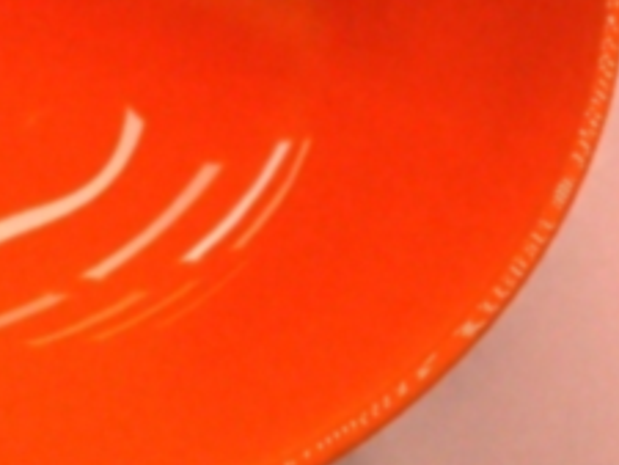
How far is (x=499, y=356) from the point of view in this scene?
0.461ft

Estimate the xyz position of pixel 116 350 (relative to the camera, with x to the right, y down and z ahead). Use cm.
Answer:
(-2.2, 1.3, 11.8)

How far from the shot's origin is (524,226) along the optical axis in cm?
8.3

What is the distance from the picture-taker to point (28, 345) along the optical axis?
11.9 cm

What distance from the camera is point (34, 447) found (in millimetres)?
104

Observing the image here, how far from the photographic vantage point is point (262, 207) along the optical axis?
12.7 centimetres

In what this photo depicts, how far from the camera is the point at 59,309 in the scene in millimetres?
123

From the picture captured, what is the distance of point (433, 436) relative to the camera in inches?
5.36

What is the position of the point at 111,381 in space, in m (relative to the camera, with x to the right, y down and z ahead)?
(-0.022, 0.016, 0.115)

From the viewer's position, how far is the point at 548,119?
93 mm

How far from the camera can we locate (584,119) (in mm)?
85
